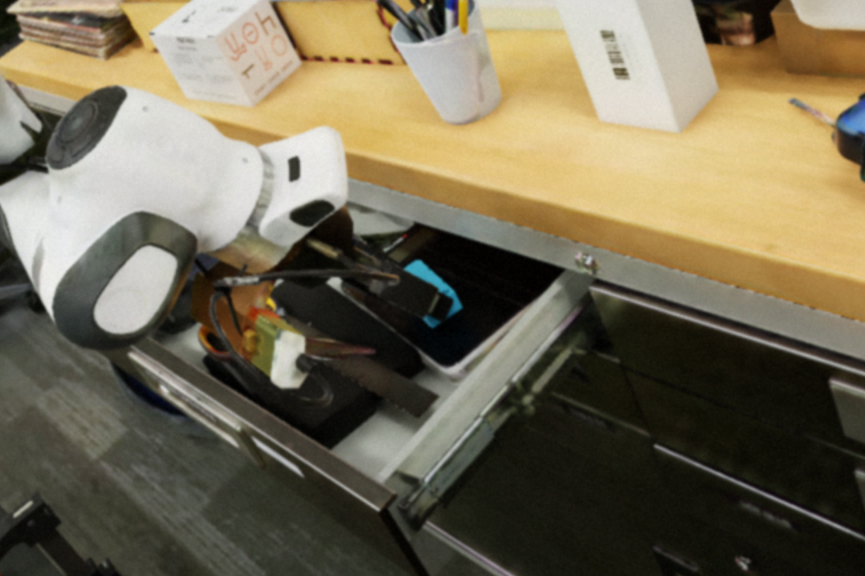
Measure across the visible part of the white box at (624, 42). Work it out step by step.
Real size ≈ 8.9 cm
Edges: (576, 58), (697, 20)
Size in pixels = √((697 − 576)² + (58 − 20)²) = 127 px
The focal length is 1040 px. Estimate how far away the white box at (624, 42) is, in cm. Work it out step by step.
Distance = focal length × real size ÷ size in pixels = 1040 × 8.9 ÷ 127 = 72.9 cm
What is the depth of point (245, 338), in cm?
75.9
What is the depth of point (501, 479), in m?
1.217
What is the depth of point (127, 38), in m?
1.465
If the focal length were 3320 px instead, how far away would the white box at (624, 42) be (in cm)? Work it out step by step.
Distance = focal length × real size ÷ size in pixels = 3320 × 8.9 ÷ 127 = 232.7 cm
